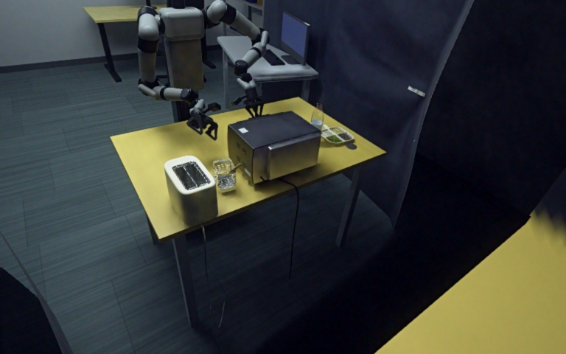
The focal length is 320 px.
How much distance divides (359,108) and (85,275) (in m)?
2.102

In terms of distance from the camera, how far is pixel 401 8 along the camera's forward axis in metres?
1.893

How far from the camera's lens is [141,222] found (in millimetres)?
2158

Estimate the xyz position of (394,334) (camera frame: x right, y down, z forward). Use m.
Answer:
(0.572, 0.806, 1.626)

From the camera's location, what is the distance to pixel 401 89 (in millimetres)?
2000

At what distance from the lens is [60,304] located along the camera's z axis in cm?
165.7

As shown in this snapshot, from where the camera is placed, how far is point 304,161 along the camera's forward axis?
1419 millimetres

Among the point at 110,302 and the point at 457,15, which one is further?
the point at 110,302

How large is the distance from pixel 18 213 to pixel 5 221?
0.086 metres

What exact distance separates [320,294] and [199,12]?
161.6cm

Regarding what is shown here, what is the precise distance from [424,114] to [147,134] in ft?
4.910

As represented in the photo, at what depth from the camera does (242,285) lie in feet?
6.010

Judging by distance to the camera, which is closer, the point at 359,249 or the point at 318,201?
the point at 359,249

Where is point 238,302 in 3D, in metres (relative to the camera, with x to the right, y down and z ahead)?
(-0.245, 0.687, 1.746)

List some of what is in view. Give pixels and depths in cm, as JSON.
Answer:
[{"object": "white divided plate", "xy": [325, 125], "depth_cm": 181.4}, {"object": "silver wire basket", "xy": [223, 185], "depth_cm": 128.8}, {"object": "white toaster", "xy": [187, 174], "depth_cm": 116.1}, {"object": "black toaster oven", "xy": [279, 134], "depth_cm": 134.3}]

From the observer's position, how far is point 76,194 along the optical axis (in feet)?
7.638

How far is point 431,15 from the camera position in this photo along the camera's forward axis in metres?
1.717

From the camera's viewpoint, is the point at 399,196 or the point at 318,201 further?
the point at 318,201
